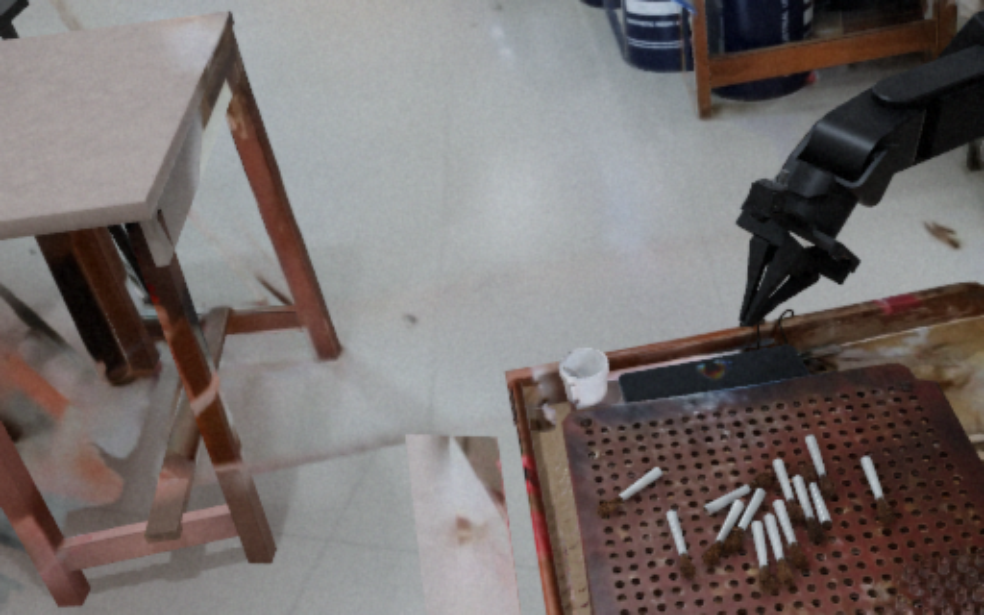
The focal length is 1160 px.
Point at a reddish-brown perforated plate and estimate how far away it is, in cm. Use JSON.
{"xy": [639, 421], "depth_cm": 102.1}
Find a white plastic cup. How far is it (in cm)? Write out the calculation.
Position in the image: (581, 391)
Opposite edges: (584, 348), (584, 405)
Apparent size = 405 − 348 = 57 px
Physical size ≈ 5.7 cm
Distance from the camera = focal length × physical size / apparent size = 1160 × 5.7 / 57 = 116.0 cm
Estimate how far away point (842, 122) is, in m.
1.020
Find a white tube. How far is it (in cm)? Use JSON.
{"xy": [769, 519], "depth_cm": 90.2}
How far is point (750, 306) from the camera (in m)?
1.040
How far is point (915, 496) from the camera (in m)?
0.908
